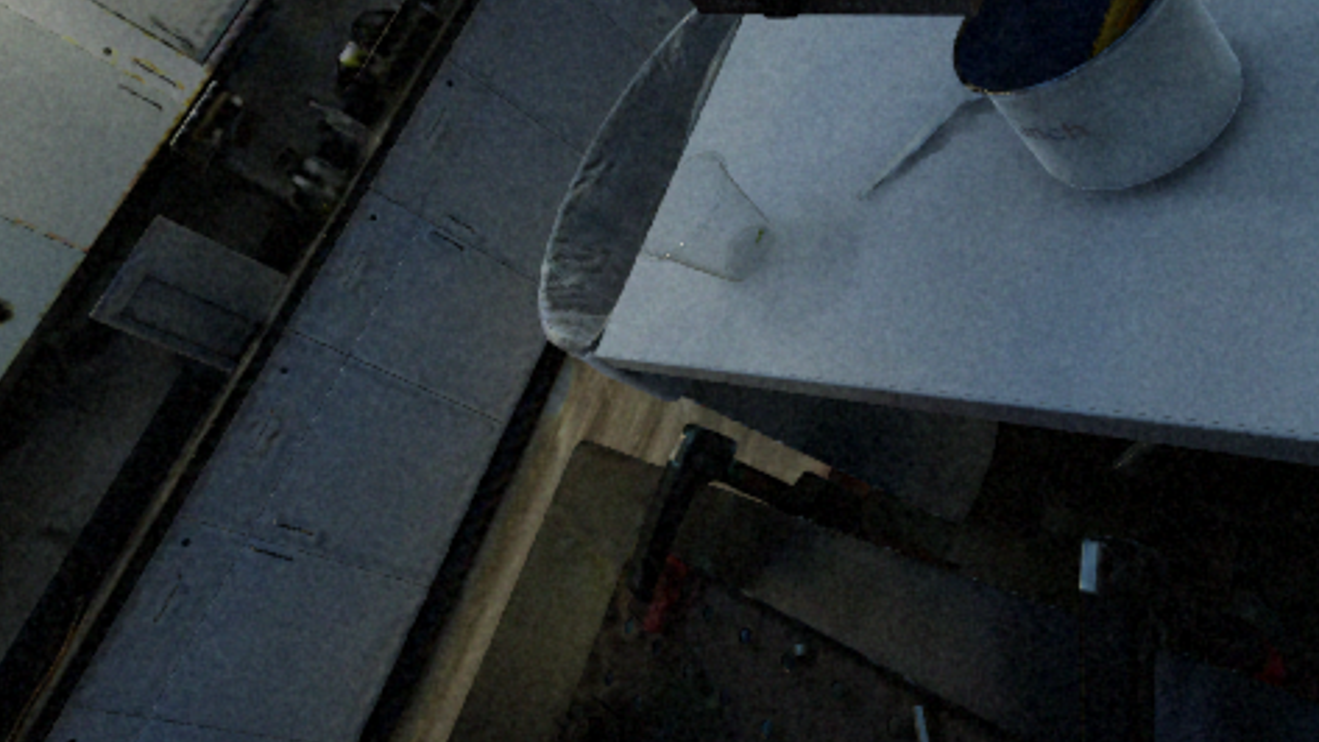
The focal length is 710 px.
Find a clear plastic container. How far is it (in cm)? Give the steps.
Pixel: (673, 227)
Opposite edges: (661, 184), (752, 275)
Size in the image = √((752 - 661)² + (275 - 184)²) = 129 px
Physical size ≈ 10.5 cm
Distance = focal length · physical size / size in the image = 710 · 10.5 / 129 = 57.8 cm
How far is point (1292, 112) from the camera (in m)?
0.30
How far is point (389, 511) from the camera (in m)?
1.98
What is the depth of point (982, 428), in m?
1.07
